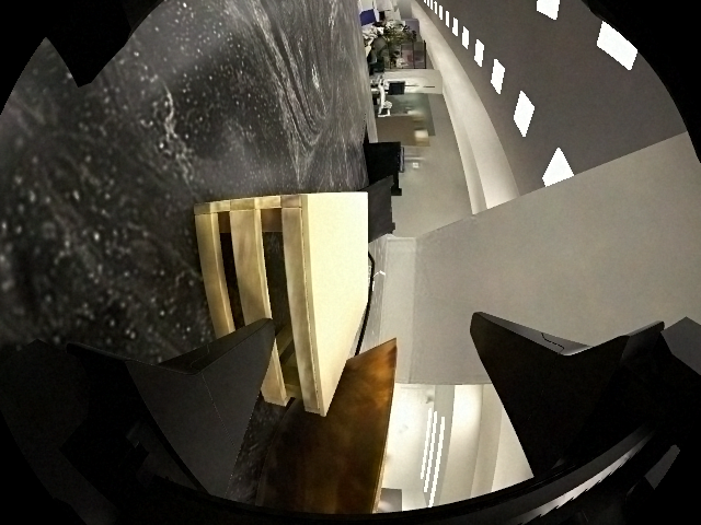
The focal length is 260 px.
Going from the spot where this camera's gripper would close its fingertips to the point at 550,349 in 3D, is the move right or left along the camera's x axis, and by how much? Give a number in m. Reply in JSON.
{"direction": "right", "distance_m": 0.048}

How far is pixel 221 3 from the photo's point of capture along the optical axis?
0.276 ft

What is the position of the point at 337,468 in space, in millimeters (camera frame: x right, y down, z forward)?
(-7, 114, 113)

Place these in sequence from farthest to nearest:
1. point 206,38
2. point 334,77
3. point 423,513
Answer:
point 334,77, point 206,38, point 423,513

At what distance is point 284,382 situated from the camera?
0.128 m

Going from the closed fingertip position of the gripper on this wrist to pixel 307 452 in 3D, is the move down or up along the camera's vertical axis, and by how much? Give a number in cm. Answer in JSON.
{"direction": "down", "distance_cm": 9.1}

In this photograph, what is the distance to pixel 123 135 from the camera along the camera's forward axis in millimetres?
61

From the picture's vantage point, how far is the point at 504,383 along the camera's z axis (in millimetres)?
78

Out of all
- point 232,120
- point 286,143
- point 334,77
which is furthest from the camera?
point 334,77

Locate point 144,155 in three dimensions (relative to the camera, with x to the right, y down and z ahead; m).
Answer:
(-0.080, -0.041, 0.073)

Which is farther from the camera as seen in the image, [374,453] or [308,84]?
[308,84]

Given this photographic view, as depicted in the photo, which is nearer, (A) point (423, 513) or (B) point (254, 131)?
(A) point (423, 513)

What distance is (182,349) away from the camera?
3.90 inches

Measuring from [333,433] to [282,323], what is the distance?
3.93 inches

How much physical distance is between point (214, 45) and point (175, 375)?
0.155m

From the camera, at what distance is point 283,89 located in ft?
0.587

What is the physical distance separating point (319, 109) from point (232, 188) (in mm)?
193

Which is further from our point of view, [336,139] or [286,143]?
[336,139]

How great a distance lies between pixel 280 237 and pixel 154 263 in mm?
120

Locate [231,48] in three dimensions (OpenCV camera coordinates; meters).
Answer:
(-0.071, -0.127, 0.107)

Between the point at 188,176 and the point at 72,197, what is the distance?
0.059m

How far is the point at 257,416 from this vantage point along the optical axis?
160 mm

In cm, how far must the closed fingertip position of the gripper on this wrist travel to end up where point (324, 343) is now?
2.8

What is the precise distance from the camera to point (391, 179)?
20.69 inches

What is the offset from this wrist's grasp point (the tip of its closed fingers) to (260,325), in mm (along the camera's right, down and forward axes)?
(-45, -4, -14)

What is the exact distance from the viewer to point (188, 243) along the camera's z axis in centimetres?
10.5

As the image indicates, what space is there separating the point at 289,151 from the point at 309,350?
168 millimetres
